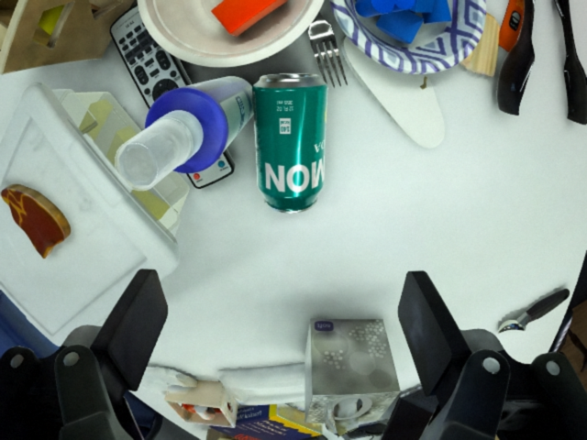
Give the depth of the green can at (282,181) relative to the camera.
Approximately 24.5 centimetres
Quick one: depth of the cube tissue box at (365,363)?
Approximately 35.4 centimetres
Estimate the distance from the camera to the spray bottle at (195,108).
Approximately 14.1 centimetres
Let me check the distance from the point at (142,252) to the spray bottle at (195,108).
Approximately 12.8 centimetres
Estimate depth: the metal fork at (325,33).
Approximately 23.1 centimetres
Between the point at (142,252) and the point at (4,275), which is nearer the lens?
The point at (142,252)
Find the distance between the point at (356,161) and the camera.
Approximately 30.1 centimetres
